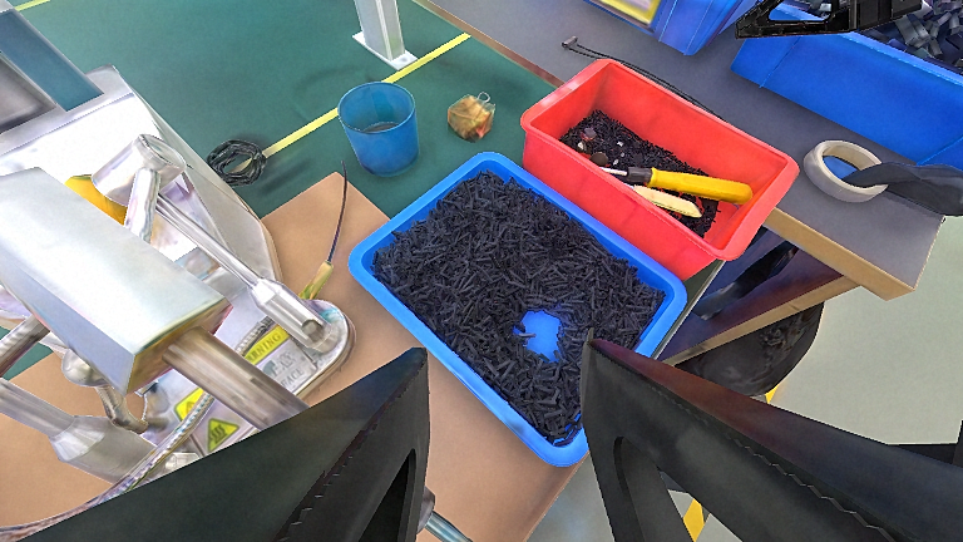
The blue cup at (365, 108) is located 34 cm from the end effector's fingertips.
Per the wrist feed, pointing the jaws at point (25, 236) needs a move up.
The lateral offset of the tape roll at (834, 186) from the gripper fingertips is 33 cm to the right.
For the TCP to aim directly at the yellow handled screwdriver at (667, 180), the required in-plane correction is 16 cm to the right and 1 cm up.
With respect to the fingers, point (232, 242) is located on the left.
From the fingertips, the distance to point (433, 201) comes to 25 cm.
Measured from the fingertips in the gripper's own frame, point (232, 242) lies 18 cm to the left, 3 cm down and 18 cm forward.
